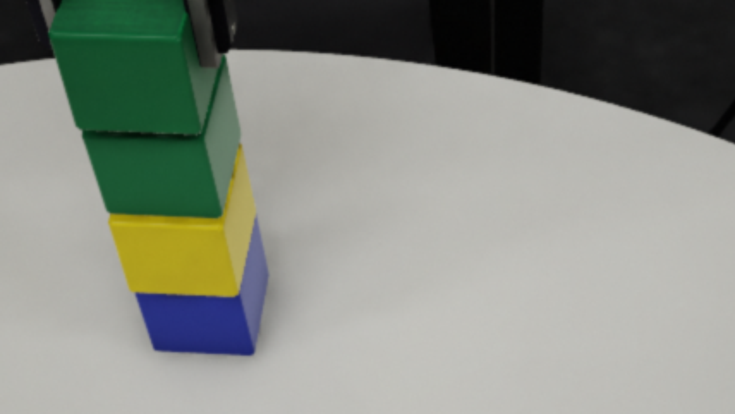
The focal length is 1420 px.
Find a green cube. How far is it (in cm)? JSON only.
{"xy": [126, 19], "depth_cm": 51.2}
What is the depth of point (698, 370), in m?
0.644
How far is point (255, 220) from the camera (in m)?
0.654
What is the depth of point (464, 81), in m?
0.772
